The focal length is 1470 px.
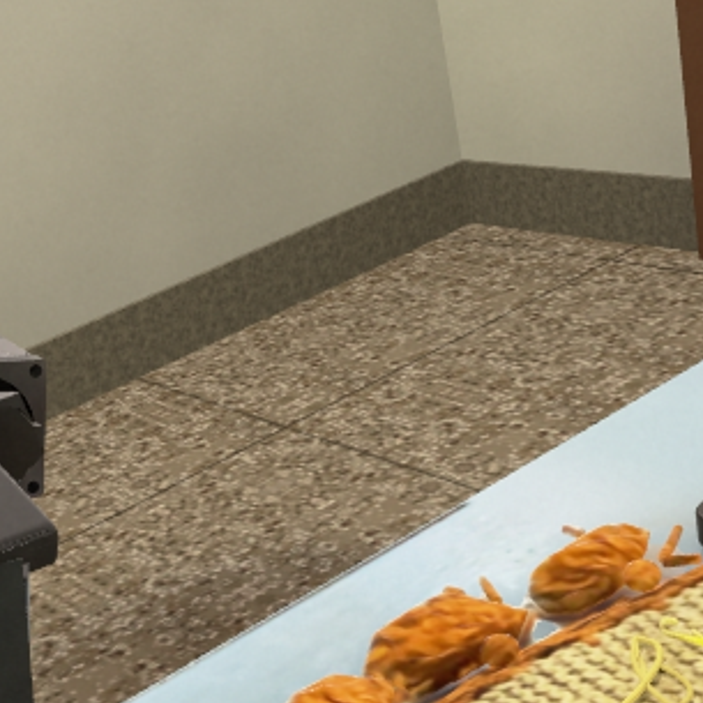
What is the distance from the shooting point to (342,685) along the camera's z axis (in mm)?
359

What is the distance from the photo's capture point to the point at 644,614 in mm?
372

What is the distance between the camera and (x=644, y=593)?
15.18 inches

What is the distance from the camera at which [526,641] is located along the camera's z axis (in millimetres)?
379
